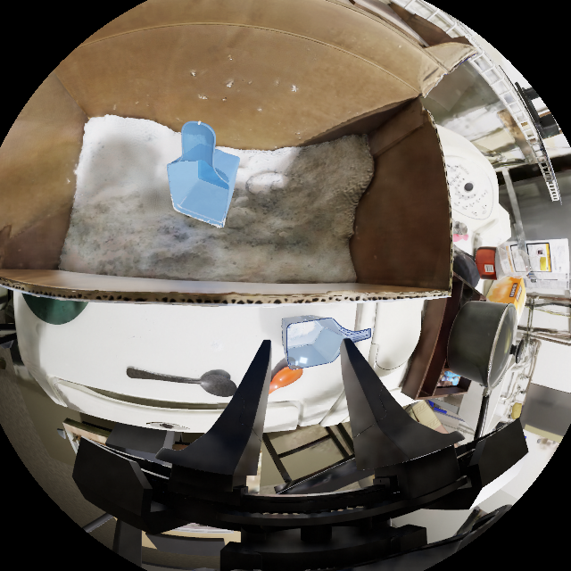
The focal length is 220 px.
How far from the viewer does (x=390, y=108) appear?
12.5cm

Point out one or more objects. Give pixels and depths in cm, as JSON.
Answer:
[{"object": "blue scoop", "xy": [309, 337], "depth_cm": 34.4}, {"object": "grey saucepan", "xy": [474, 319], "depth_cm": 32.7}]

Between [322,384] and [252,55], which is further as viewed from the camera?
[322,384]

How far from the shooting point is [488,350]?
0.891ft

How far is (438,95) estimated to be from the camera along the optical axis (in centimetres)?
35.8

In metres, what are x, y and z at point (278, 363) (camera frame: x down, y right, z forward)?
(0.124, -0.011, 0.332)

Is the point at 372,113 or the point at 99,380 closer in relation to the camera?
the point at 372,113

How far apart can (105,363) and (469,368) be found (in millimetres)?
673

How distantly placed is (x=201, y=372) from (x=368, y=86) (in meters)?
0.390

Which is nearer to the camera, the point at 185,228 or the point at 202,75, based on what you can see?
the point at 202,75

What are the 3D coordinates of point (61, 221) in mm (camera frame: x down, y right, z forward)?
(-56, -196, 112)

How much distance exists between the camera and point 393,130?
138mm

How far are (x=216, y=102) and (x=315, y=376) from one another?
1.305 feet

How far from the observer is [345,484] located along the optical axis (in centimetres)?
69.8

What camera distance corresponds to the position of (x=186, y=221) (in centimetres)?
21.1

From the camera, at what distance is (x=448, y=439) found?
4.7 centimetres

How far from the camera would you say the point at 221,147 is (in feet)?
0.700

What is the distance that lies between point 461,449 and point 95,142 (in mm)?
366
